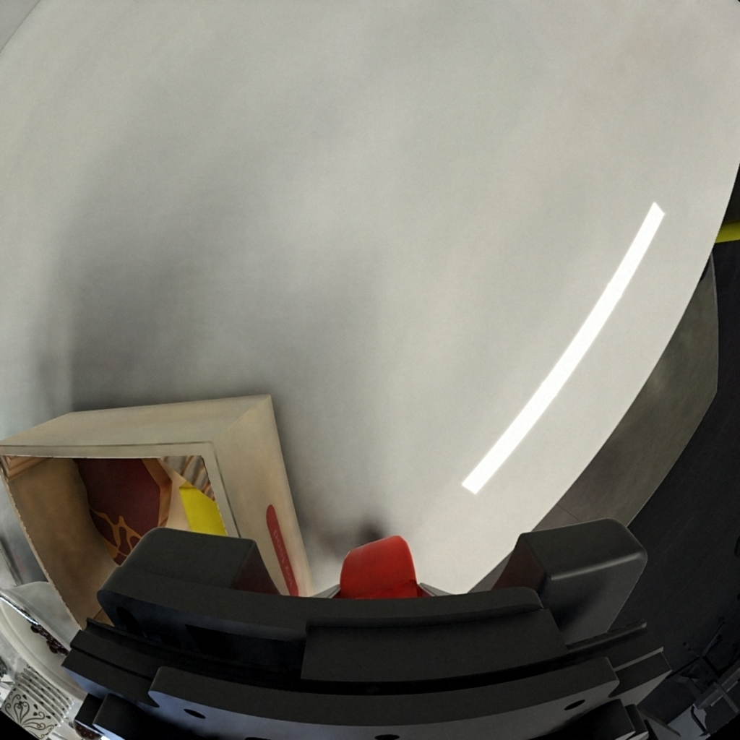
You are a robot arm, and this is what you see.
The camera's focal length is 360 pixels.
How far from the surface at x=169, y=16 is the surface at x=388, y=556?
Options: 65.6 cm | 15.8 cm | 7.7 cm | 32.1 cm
32.1 cm
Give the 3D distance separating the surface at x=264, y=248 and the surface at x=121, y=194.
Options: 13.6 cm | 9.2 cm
9.2 cm
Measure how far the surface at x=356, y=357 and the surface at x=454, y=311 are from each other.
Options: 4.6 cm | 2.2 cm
4.6 cm
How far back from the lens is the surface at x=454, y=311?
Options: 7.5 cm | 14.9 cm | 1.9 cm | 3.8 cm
14.9 cm
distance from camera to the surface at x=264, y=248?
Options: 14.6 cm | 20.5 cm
14.6 cm
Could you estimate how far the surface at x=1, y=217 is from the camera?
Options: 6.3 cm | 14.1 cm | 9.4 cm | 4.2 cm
14.1 cm
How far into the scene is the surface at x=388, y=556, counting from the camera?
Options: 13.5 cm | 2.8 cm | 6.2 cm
13.5 cm
